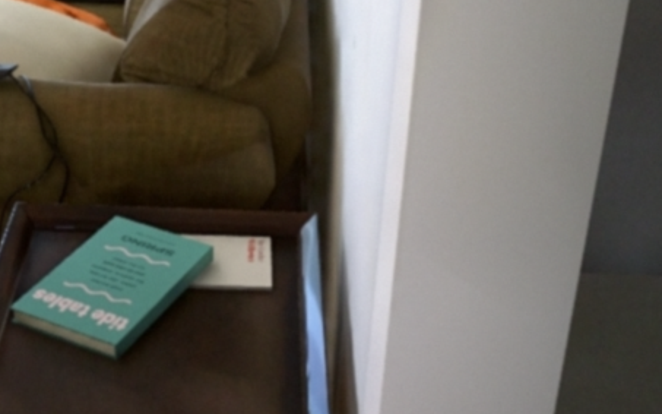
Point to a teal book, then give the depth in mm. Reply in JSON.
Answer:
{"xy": [108, 302], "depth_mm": 1558}

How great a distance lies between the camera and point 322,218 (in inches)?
92.72

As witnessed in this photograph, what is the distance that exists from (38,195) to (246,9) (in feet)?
1.44

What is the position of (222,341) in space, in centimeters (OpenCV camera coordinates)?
(-13.3, 16.4, 154.8)

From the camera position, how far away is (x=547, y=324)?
106.4 centimetres

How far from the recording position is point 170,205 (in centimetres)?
199.7

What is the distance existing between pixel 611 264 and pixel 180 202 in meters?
1.32

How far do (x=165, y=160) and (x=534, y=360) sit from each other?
997mm

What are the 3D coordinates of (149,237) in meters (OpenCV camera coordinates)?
(-0.242, 0.041, 1.681)

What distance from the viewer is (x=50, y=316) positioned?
152.8 cm

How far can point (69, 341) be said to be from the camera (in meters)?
1.52

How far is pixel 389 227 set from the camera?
1076mm

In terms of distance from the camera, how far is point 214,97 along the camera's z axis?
2.00 metres

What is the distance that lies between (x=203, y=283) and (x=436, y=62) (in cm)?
77.3

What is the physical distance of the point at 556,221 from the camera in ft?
3.33

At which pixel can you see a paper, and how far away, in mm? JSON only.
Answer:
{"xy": [252, 252], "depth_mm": 1715}
